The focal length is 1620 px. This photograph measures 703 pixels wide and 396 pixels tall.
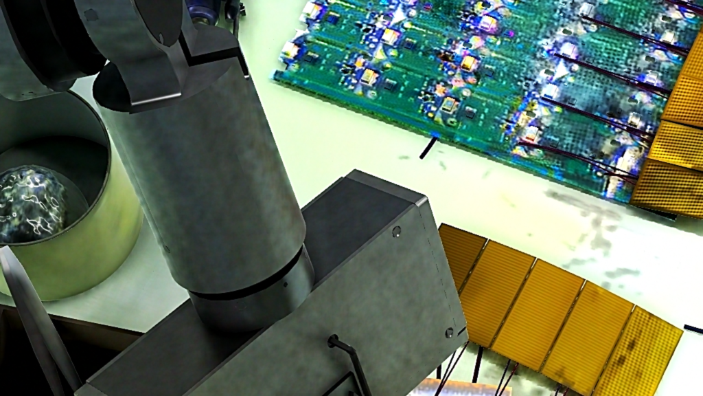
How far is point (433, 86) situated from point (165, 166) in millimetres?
295

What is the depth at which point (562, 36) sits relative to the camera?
822mm

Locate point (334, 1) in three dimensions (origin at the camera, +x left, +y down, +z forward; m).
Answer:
(0.009, -0.101, 0.838)

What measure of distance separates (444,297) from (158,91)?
0.550 feet

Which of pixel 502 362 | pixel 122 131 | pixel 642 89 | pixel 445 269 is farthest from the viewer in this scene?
pixel 642 89

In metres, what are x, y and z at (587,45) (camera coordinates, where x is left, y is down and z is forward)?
(-0.119, -0.077, 0.819)

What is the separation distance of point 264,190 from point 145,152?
0.045m

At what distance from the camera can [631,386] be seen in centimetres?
73.5

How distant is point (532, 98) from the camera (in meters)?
0.806

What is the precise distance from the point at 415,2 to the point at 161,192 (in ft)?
1.050

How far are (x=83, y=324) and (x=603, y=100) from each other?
279 mm

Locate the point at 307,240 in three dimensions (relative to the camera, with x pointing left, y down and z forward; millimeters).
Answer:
(17, 16, 617)

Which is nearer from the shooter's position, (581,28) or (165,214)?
(165,214)

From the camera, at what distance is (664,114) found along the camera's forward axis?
31.17 inches

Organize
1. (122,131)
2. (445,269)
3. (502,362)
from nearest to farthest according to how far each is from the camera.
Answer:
(122,131)
(445,269)
(502,362)

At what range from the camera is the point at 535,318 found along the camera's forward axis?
0.746 m

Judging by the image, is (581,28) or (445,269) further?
(581,28)

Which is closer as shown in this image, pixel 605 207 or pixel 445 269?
pixel 445 269

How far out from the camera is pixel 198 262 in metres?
0.563

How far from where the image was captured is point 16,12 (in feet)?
1.639

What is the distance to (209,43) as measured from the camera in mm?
551

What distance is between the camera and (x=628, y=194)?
77.9 cm

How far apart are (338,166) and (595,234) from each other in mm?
129
